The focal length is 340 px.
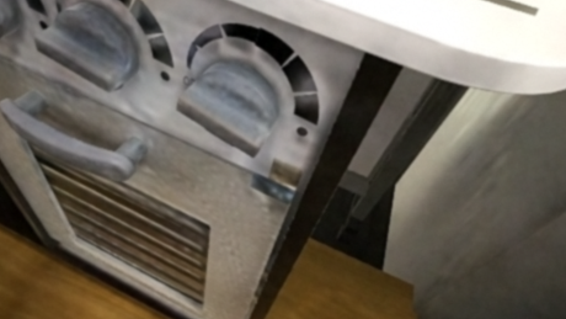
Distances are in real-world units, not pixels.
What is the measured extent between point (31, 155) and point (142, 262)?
0.529 ft

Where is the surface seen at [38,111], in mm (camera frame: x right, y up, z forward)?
(-162, 31, 216)

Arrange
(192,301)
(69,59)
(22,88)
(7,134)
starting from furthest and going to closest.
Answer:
(192,301) > (7,134) > (22,88) > (69,59)

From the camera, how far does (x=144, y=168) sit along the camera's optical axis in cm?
22.8

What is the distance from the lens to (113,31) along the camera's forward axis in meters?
0.143

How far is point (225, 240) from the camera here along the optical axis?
0.251 metres

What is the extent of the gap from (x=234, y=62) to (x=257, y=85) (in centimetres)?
1.5

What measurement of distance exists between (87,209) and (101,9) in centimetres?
25.6

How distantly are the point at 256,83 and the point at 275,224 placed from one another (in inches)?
4.14

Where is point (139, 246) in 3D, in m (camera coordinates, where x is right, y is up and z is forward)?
(-0.153, -0.093, 0.347)

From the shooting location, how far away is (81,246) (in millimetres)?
413

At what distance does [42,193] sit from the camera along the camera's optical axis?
0.343 m

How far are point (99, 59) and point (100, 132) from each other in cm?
8.8

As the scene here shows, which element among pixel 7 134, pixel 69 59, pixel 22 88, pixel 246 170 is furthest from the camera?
pixel 7 134

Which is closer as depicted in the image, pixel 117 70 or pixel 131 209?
pixel 117 70

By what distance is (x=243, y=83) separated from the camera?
13.3 cm

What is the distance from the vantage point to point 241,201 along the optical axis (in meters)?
0.210

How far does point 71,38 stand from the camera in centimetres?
14.8

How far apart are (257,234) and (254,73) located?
0.410ft

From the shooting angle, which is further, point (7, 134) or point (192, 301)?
point (192, 301)

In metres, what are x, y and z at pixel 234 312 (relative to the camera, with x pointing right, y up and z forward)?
(-0.052, -0.159, 0.347)

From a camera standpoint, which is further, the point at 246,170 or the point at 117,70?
the point at 246,170

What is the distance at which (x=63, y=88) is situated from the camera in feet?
0.669
